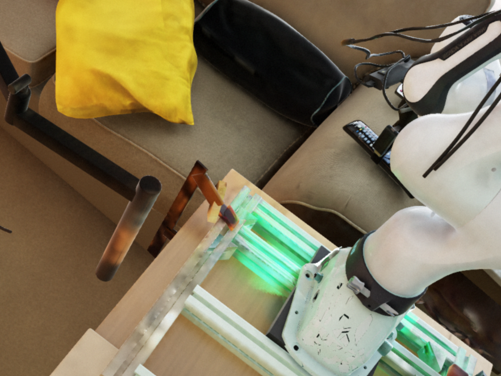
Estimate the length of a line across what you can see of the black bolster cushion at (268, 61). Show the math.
Actual span ~ 20.7 cm
Endpoints: (247, 91), (293, 28)
Span in the image = sqrt((293 - 247)**2 + (91 - 28)**2) = 78 px
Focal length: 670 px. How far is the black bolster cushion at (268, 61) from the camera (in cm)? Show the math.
Distance = focal length * actual span / span in the image = 670 * 20.7 / 78 = 177.8 cm
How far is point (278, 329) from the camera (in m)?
1.024
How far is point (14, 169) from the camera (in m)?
1.925
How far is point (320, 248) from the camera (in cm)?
114.3
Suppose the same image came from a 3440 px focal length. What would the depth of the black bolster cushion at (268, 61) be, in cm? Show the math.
Distance = focal length * actual span / span in the image = 3440 * 20.7 / 78 = 912.9 cm
